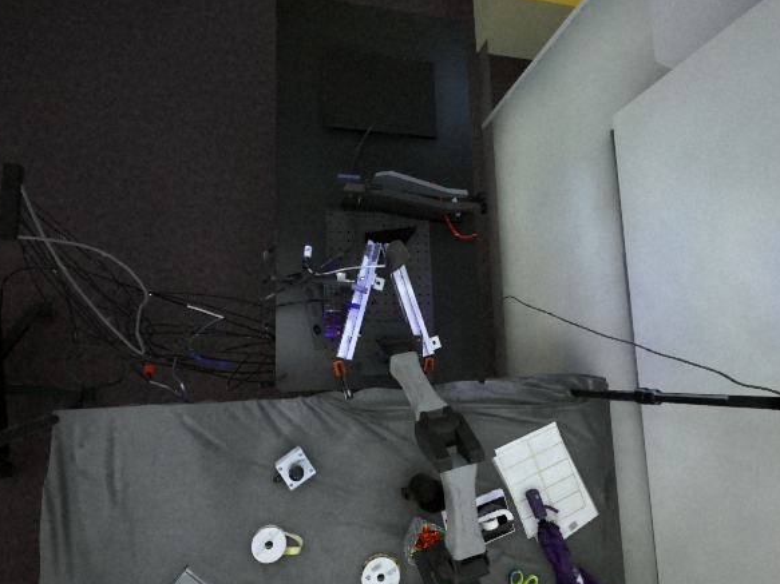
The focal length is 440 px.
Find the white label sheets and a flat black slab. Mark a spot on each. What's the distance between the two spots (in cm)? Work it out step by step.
White label sheets: pixel (530, 456), depth ~ 128.7 cm
Flat black slab: pixel (387, 95), depth ~ 130.9 cm
Gap across the image ~ 115.5 cm
Depth gap = 130.9 - 128.7 = 2.2 cm
Distance = sqrt(gap across the image**2 + depth gap**2) = sqrt(115.5**2 + 2.2**2) = 115.5 cm
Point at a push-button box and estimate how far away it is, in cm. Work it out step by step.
Location: (286, 467)
Opposite edges: (274, 482), (307, 459)
Span in pixels = sqrt((307 - 274)**2 + (482 - 459)**2) = 40 px
True span ~ 10.3 cm
Distance from the camera = focal length * true span / span in pixels = 440 * 10.3 / 40 = 113.3 cm
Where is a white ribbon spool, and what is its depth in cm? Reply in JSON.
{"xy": [278, 548], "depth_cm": 108.3}
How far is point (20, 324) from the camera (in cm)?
157.0
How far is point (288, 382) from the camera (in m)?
1.158
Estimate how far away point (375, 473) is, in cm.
118.1
